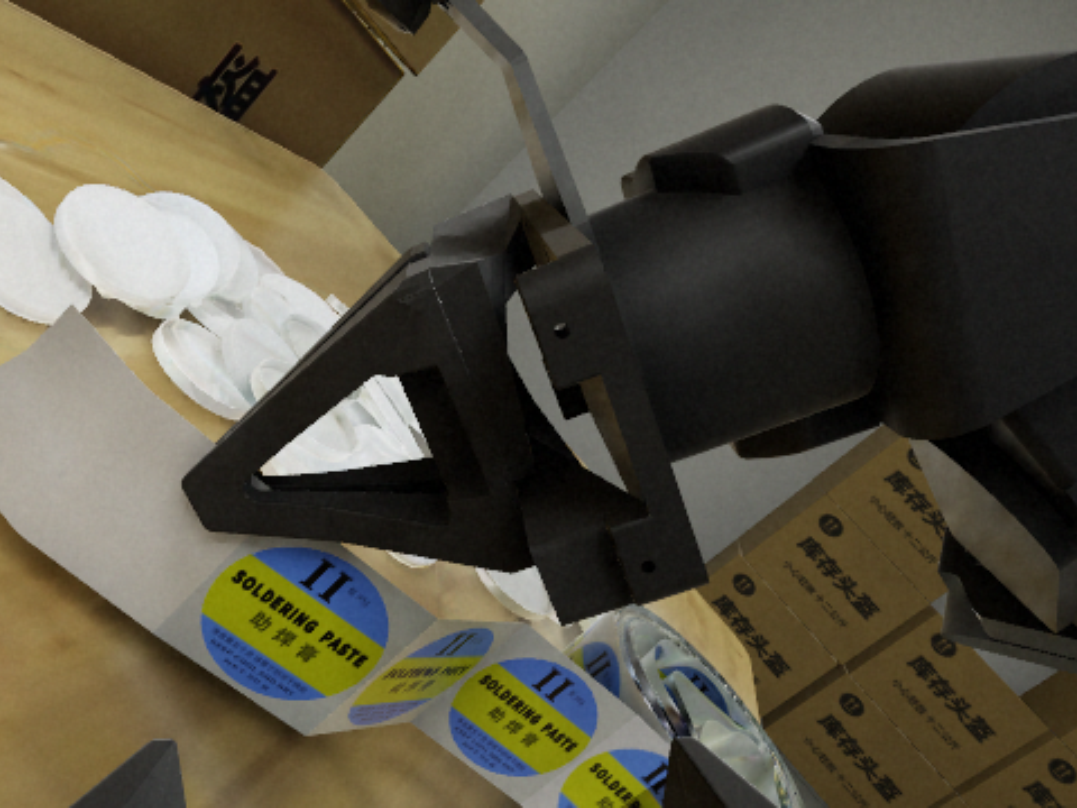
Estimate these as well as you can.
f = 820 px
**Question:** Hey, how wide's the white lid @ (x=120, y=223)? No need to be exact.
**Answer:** 5 cm

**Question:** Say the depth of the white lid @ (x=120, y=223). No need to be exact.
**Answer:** 32 cm

